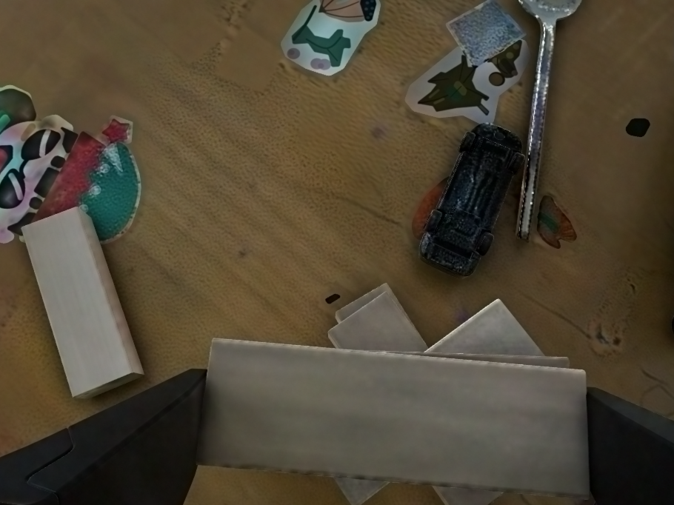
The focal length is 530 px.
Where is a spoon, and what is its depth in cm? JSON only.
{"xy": [547, 18], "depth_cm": 25.5}
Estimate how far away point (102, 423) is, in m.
0.078
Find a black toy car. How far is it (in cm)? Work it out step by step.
Pixel: (464, 203)
Edges: (445, 188), (499, 212)
Size in the image = sqrt((499 - 445)^2 + (212 - 188)^2) = 59 px
True size ≈ 2.5 cm
Distance = focal length * true size / size in the image = 530 * 2.5 / 59 = 22.5 cm
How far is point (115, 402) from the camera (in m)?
0.216
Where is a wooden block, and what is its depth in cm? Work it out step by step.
Pixel: (519, 421)
Edges: (202, 401), (587, 435)
Size in the image = sqrt((587 - 202)^2 + (435 - 401)^2) = 386 px
True size ≈ 7.5 cm
Distance = focal length * true size / size in the image = 530 * 7.5 / 386 = 10.3 cm
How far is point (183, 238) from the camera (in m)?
0.233
